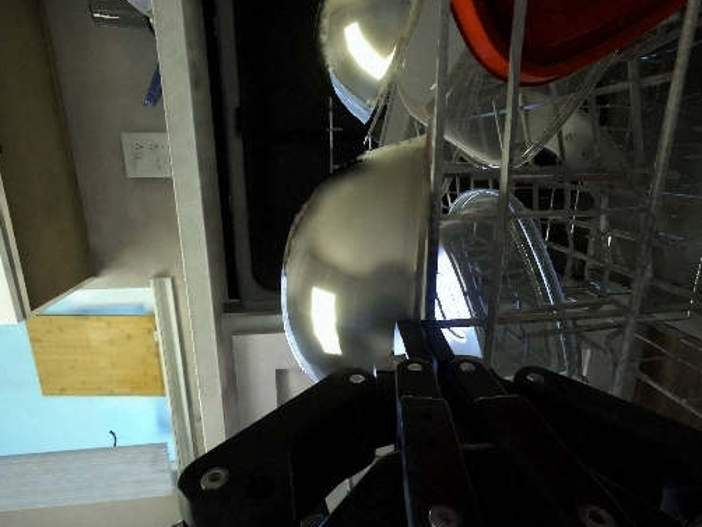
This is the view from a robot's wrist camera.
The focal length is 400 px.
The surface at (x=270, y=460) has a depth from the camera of 9 cm.
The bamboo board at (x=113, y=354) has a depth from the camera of 135 cm.
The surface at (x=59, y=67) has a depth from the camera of 109 cm.
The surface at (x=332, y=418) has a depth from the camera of 10 cm.
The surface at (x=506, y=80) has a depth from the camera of 20 cm.
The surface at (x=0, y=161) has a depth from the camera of 89 cm.
